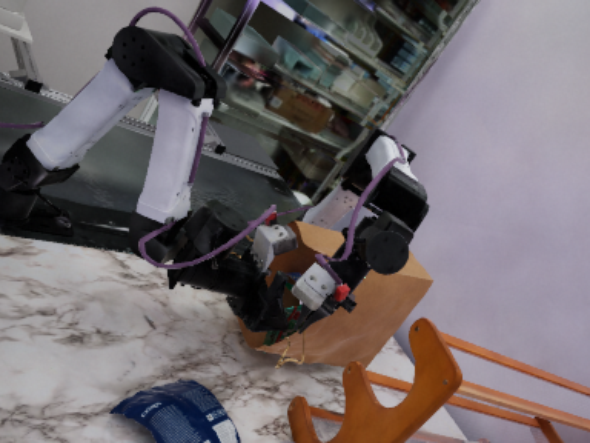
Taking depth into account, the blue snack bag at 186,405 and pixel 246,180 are 0.932 m apart.
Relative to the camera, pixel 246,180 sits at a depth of 1.518 m.
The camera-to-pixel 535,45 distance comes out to 1.171 m.
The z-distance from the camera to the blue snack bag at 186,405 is 0.659 m.
